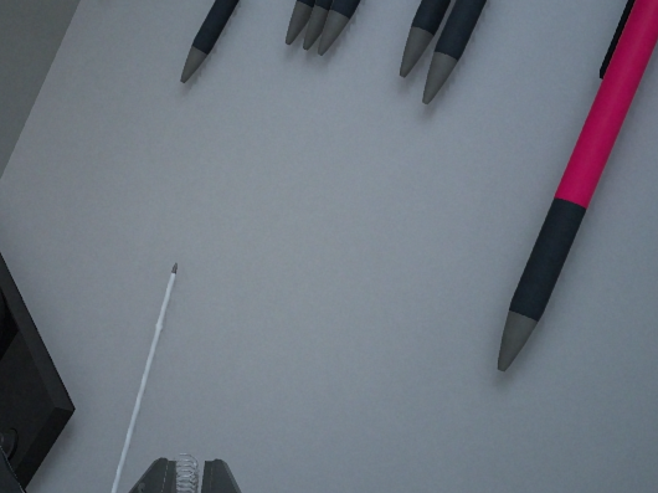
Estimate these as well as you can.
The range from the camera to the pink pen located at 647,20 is 29.1 centimetres.
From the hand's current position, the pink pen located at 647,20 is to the right.
